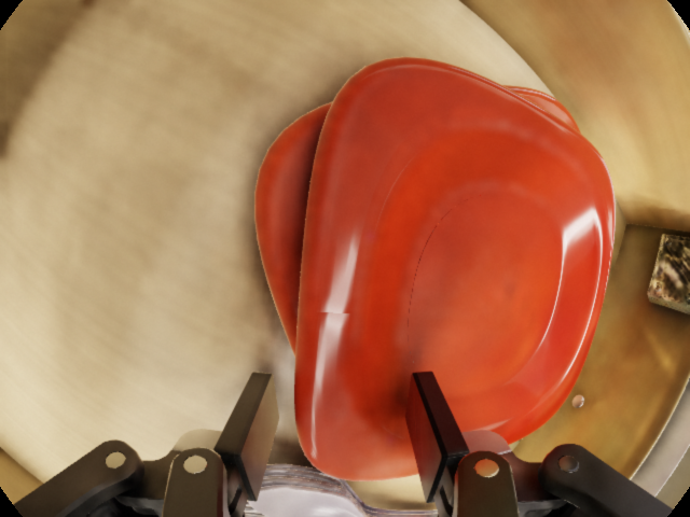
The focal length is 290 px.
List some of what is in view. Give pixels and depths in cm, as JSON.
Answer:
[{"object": "red plate", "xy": [437, 241], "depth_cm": 8.8}]

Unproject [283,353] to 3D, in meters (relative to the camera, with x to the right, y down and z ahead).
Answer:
(-0.020, 0.031, 0.088)

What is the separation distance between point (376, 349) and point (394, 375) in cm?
1.6

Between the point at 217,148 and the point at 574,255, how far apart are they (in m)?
0.151

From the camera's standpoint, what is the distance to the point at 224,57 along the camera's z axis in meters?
0.068

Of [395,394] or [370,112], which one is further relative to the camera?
[395,394]

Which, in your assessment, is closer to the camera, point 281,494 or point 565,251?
point 281,494

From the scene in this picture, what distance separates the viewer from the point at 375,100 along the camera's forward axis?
0.204 ft

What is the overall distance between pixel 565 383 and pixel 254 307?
14.9 centimetres

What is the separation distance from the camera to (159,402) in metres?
0.080

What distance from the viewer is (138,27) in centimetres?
5.7

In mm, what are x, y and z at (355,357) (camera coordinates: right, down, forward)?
(3, 26, 73)

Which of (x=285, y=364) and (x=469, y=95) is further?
(x=285, y=364)

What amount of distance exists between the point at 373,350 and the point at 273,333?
3.2 centimetres

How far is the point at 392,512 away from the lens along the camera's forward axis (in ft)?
0.345

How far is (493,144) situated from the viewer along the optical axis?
0.078 metres

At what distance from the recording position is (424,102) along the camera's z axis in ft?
0.213

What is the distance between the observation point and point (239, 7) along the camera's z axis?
6.5 cm
